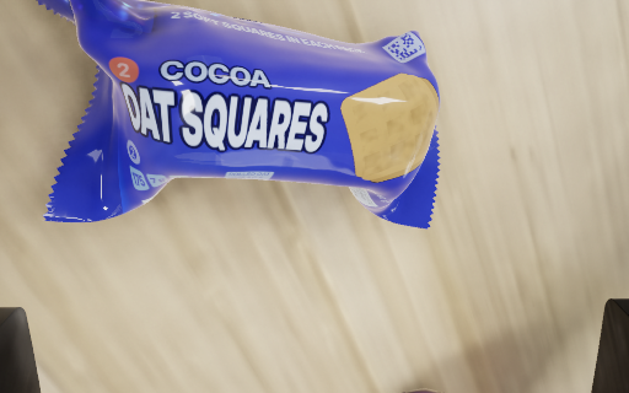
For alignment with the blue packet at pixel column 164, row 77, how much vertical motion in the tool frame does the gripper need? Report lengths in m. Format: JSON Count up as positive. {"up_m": 0.029}
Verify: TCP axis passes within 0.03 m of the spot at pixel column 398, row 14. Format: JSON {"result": false}
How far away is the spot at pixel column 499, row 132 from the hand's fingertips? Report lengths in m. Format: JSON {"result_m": 0.204}
